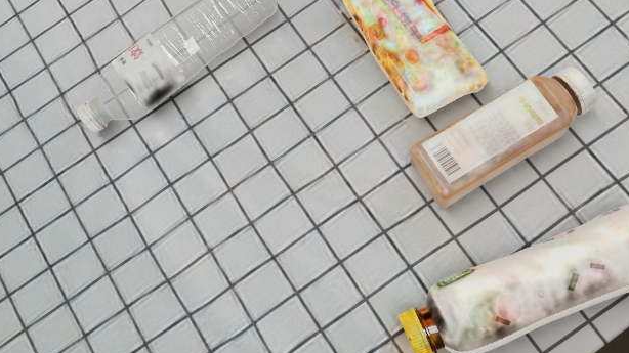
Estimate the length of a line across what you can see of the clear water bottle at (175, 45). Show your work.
Actual size ≈ 5.8 cm
Edges: (160, 25), (197, 73)
Size in the image = √((197 - 160)² + (73 - 25)²) = 61 px
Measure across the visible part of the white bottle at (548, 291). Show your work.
Actual size ≈ 5.8 cm
Edges: (530, 246), (559, 318)
Size in the image = √((559 - 530)² + (318 - 246)²) = 78 px
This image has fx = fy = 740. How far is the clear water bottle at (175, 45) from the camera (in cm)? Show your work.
Depth = focal length × actual size / size in the image = 740 × 5.8 / 61 = 70.4 cm
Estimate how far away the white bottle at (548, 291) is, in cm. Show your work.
Depth = focal length × actual size / size in the image = 740 × 5.8 / 78 = 55.0 cm
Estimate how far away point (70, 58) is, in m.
0.78
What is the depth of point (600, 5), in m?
0.69
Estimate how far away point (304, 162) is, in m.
0.70
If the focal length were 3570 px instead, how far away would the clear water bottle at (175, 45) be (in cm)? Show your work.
Depth = focal length × actual size / size in the image = 3570 × 5.8 / 61 = 339.4 cm
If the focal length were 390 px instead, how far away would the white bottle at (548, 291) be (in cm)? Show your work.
Depth = focal length × actual size / size in the image = 390 × 5.8 / 78 = 29.0 cm
